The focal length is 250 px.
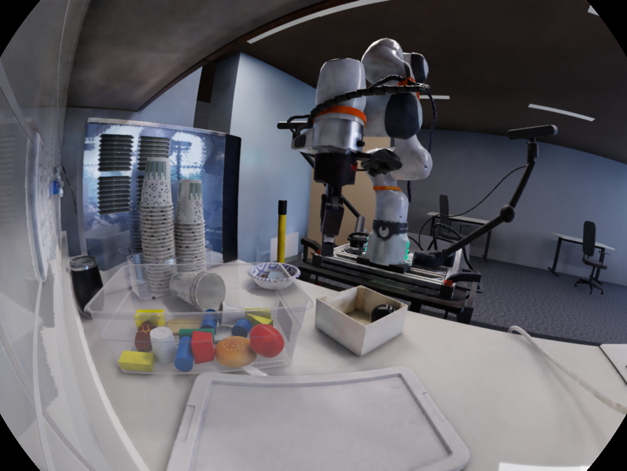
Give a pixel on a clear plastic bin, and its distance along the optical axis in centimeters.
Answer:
(193, 287), 44.4 centimeters

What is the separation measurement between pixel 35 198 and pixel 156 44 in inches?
20.07

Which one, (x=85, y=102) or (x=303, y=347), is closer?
(x=303, y=347)

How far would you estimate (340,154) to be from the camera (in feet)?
1.220

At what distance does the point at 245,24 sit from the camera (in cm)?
35.3

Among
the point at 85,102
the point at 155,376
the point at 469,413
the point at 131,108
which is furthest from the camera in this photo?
the point at 131,108

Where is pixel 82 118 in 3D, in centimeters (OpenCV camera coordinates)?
(-92.1, -46.4, 60.4)

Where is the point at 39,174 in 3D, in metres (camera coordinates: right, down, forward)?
(-0.217, -0.048, 0.105)

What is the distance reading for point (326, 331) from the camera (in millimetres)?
458

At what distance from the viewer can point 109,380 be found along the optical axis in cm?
23.5

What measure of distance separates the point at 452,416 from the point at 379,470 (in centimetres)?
13.9

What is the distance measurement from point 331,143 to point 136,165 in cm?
50.8

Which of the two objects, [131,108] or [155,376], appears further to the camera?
[131,108]

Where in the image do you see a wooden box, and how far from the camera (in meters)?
(350, 329), 0.405 meters

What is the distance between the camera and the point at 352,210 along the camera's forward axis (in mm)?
1196

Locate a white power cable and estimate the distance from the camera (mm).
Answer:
[523, 332], 385 mm

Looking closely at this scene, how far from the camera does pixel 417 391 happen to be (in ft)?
0.936

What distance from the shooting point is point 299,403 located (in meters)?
0.274

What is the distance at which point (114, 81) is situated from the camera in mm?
479

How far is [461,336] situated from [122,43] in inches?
39.05
